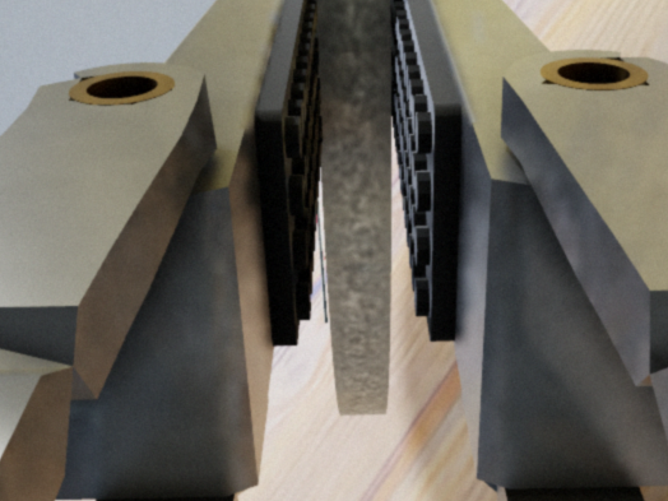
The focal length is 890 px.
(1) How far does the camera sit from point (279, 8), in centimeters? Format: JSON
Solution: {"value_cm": 8.8}
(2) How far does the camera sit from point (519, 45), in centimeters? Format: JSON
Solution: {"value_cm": 7.2}
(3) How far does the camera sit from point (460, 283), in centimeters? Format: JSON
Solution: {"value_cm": 6.6}
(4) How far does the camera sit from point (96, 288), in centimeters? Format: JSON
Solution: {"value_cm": 3.2}
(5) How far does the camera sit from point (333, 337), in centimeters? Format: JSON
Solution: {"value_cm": 13.3}
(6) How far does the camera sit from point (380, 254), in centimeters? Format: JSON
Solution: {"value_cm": 12.0}
